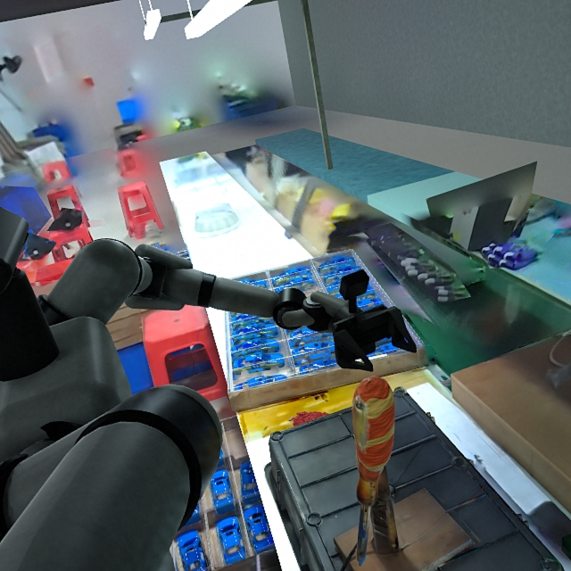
### Quick one: depth of the wrapped post at (403, 526) in cm?
68.3 cm

### Find the distance between the point at (41, 467) and the camera. (Unit: cm)
37.1 cm

### Is distance camera to the point at (364, 313) smaller than 100 cm?
yes

### Distance of the wrapped post at (403, 526) relative to the point at (15, 296) in cm?
55.3 cm

### Which sits further from the lens, the point at (150, 335) or the point at (15, 296)?
the point at (150, 335)

